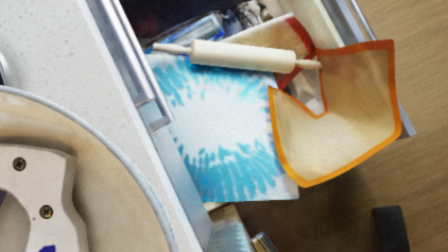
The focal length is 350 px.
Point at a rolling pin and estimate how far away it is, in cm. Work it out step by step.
Pixel: (217, 51)
Edges: (153, 46), (321, 65)
Span in pixels = sqrt((321 - 153)^2 + (65 - 46)^2) = 169 px
Real span: about 44.7 cm
Depth = focal length * real span / span in pixels = 350 * 44.7 / 169 = 92.6 cm
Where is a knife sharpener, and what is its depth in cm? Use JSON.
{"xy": [61, 228], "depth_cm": 18.3}
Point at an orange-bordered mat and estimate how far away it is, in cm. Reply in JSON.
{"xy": [372, 87], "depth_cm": 76.6}
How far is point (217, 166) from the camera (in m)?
0.842
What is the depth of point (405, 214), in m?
1.086
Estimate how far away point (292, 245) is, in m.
1.127
